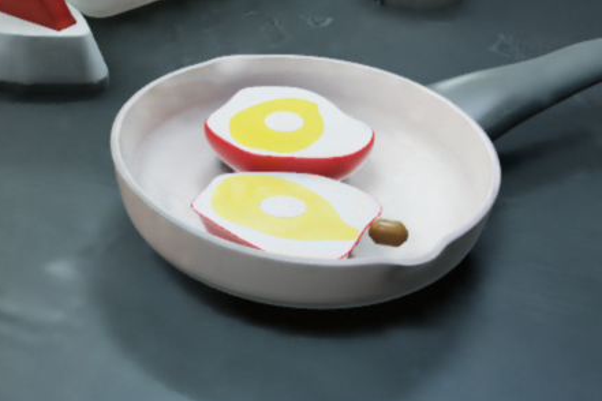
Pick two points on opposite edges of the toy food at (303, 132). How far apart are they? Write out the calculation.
Real span ≈ 5.6 cm
Edge pixels: (204, 124), (373, 139)
Span in pixels = √((373 - 204)² + (139 - 124)²) = 170 px
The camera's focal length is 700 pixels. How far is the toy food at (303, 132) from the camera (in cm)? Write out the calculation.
Depth = focal length · real span / span in pixels = 700 · 5.6 / 170 = 23.1 cm
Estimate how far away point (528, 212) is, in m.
0.235
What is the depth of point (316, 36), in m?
0.348
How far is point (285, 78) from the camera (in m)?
0.262
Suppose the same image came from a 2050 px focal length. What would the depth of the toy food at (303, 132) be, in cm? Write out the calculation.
Depth = focal length · real span / span in pixels = 2050 · 5.6 / 170 = 67.5 cm
